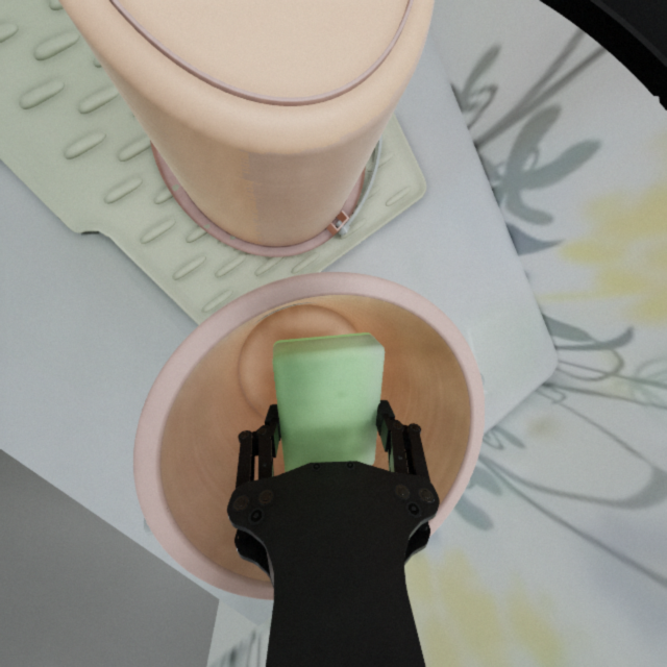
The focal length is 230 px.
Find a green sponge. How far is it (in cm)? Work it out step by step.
Pixel: (319, 389)
Opposite edges: (277, 406), (380, 397)
Size in pixels = √((380 − 277)² + (406 − 397)²) = 103 px
Real size ≈ 6.8 cm
Depth = focal length × real size / size in pixels = 230 × 6.8 / 103 = 15.2 cm
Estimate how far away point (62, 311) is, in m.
0.214
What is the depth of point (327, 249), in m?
0.257
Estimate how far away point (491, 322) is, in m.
0.331
